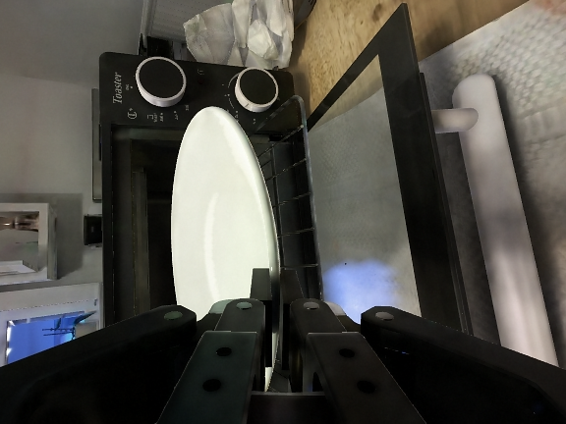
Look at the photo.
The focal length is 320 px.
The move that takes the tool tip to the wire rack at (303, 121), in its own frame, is 0.02 m to the right, 0.09 m up and 0.10 m forward.
